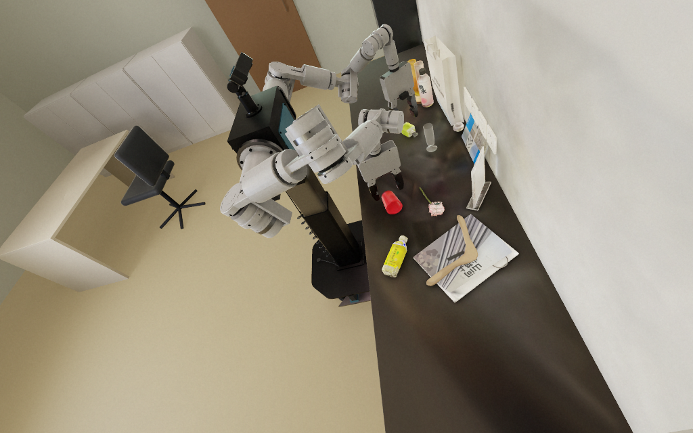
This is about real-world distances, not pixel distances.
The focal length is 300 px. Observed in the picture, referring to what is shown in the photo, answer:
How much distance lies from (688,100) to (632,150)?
0.412ft

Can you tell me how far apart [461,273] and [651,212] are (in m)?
0.645

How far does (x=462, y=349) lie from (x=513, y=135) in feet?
2.298

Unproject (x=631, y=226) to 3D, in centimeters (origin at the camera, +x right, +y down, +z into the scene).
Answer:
(50.4, 1.7, 53.8)

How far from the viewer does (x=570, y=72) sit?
59.2cm

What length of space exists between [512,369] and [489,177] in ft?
2.500

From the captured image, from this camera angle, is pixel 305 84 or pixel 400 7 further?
pixel 400 7

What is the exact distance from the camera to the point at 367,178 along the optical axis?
1181mm

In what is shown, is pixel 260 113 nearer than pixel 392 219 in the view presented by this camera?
Yes

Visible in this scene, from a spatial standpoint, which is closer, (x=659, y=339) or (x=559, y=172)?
(x=659, y=339)

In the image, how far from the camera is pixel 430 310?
106.8 cm

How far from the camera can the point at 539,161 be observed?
0.837m

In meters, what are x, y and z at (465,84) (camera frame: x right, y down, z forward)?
(0.543, -0.605, 1.392)

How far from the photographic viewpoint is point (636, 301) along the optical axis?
1.912 feet

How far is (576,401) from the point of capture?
2.620ft

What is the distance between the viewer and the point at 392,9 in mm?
2057

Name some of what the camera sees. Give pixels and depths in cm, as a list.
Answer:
- yellow bottle (395, 255): 118.7 cm
- pale pink bottle (426, 86): 166.2 cm
- display stand (483, 186): 129.6 cm
- white paper bag (441, 53): 150.4 cm
- grey magazine (459, 283): 105.7 cm

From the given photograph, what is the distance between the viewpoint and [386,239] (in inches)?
51.57
